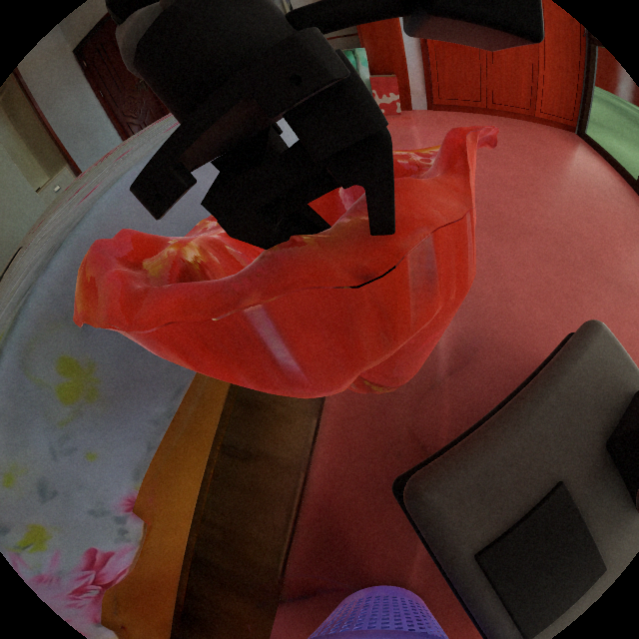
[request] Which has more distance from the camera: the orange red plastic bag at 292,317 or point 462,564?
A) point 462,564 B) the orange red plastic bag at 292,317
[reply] A
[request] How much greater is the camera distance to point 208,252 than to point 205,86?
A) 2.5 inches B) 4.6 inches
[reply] B
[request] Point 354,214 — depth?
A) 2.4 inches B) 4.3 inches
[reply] B
